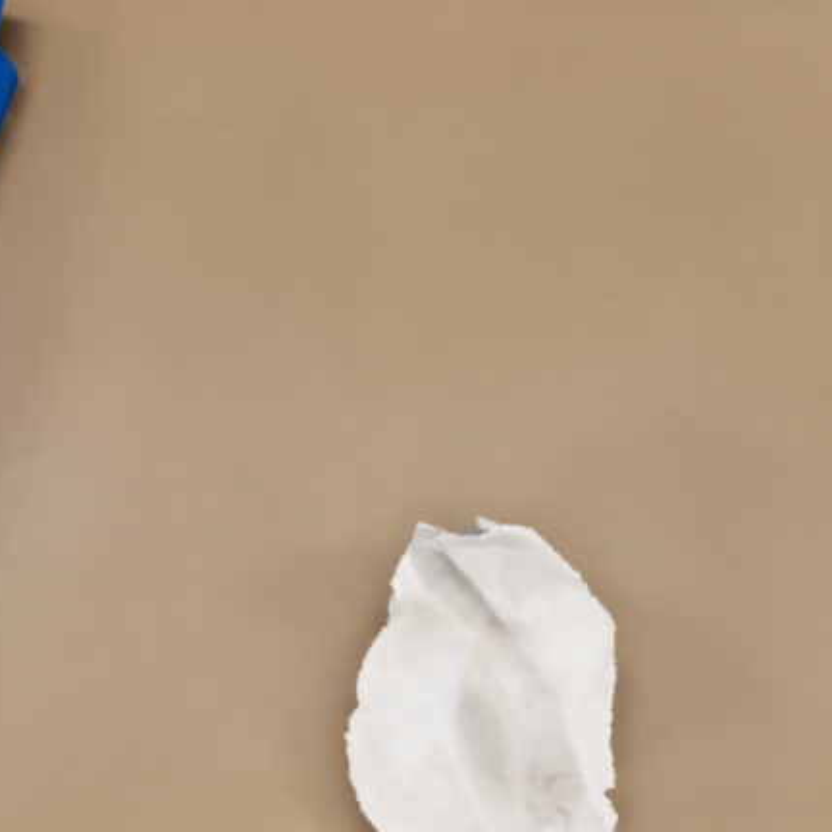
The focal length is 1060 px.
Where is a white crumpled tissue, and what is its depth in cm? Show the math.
Pixel: (492, 754)
Opposite edges: (358, 674), (616, 674)
Size in pixels = 616 - 358 = 258 px
Physical size: about 6.3 cm
Depth = focal length * physical size / size in pixels = 1060 * 6.3 / 258 = 25.9 cm
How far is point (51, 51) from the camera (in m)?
0.331
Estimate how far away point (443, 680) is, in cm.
25.4
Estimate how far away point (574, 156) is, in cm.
33.0
